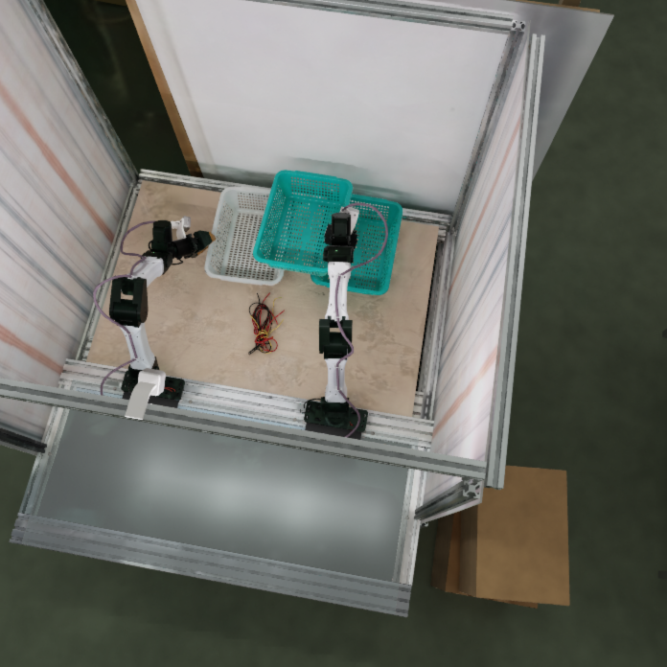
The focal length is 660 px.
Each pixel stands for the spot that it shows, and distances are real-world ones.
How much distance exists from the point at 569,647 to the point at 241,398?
1668mm

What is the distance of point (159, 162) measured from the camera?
3.342 metres

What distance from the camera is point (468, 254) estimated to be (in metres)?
1.958

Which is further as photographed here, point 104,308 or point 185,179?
point 185,179

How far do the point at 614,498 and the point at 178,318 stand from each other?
1948 millimetres

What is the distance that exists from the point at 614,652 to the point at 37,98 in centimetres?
281.6

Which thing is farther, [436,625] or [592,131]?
[592,131]

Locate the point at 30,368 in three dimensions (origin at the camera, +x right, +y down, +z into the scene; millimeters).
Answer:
(-922, 106, 2014)

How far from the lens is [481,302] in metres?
1.553

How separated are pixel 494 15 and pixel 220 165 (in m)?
1.240

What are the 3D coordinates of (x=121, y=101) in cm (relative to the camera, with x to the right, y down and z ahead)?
(-111.5, -122.3, 346.5)

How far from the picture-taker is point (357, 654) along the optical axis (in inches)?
102.79

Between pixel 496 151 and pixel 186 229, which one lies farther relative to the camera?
pixel 186 229

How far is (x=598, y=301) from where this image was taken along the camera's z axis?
3056 millimetres

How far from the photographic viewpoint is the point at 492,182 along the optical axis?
1693 mm

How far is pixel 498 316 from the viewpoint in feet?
4.198

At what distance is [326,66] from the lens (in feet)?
5.992

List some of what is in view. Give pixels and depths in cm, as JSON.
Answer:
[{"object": "teal plastic basket", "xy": [285, 181], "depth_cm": 221.4}, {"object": "cartons", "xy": [498, 553], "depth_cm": 200.9}, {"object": "white plastic basket", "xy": [225, 195], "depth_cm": 229.9}]
